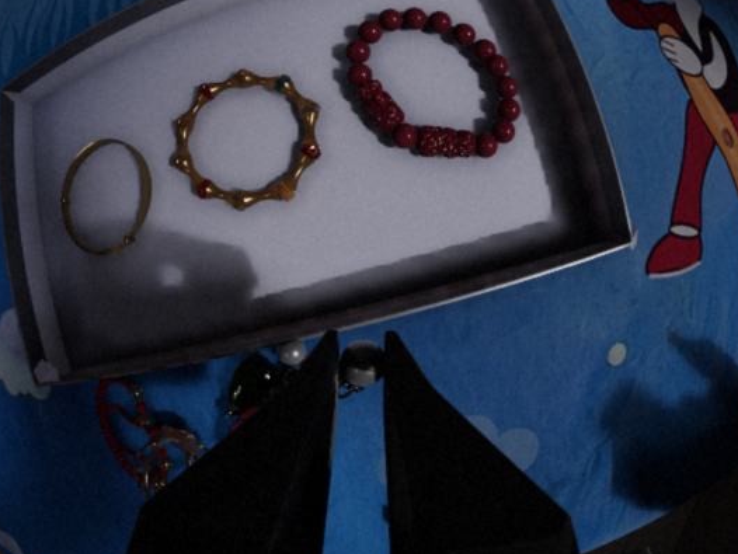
The range from the camera to the surface at (302, 197) is 17.1 cm.
Measured in 3D, the distance from the dark red bead bracelet @ (434, 143) to the rose gold flower ornament @ (190, 443) is 18.6 cm.
The real-world distance between the red cord bracelet @ (143, 421) and the gold bangle @ (76, 161) is approximately 14.6 cm.
The surface at (187, 28) sits 16.5 cm from the camera.
The Euclidean distance from the gold bracelet @ (279, 194) to the pearl pendant @ (354, 359) measures 9.0 cm.
The depth of the pearl pendant @ (354, 359) is 10.3 cm.
